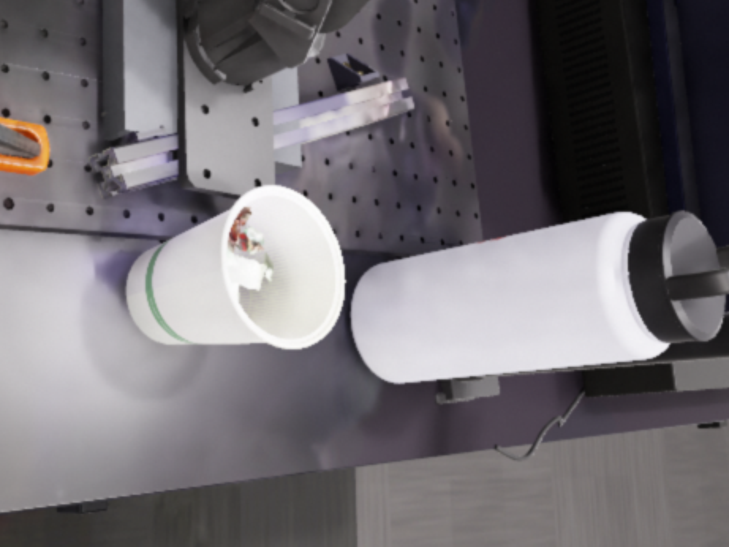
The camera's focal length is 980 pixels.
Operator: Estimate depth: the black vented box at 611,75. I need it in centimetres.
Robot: 92.7 cm
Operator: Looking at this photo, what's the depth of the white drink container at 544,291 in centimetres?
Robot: 60.5 cm
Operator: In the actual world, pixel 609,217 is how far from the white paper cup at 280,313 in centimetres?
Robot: 20.7 cm
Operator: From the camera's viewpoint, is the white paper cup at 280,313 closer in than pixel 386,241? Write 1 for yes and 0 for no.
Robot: 1
